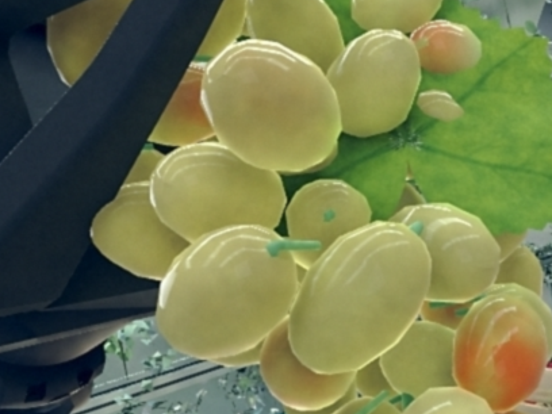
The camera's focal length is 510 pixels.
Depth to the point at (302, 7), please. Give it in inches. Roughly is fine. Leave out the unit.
4
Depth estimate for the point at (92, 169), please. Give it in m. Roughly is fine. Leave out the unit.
0.09
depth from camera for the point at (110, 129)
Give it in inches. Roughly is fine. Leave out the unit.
3
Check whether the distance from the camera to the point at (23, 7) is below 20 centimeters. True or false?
True
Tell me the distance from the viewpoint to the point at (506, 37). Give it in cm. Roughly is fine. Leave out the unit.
11
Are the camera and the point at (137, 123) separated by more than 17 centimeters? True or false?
False
